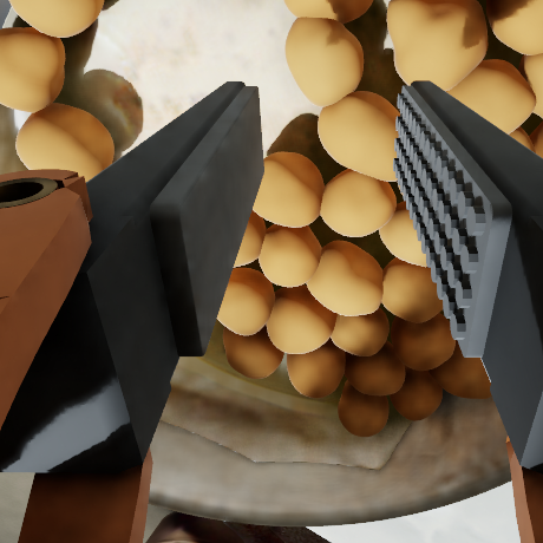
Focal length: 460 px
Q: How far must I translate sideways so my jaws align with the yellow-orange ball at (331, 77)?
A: Right by 1 mm
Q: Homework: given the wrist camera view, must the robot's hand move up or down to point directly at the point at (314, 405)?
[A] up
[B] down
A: [B]
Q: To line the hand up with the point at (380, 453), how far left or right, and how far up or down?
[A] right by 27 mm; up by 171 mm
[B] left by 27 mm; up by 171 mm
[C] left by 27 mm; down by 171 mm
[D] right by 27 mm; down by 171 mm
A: [D]
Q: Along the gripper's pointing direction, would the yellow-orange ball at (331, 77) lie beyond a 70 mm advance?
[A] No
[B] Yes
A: [A]
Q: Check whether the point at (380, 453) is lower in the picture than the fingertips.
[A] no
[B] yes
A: [B]
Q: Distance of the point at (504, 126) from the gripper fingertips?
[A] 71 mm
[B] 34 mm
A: [A]
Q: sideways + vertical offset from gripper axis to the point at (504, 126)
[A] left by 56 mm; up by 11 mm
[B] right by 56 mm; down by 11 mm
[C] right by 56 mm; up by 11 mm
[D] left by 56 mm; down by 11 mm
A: [B]
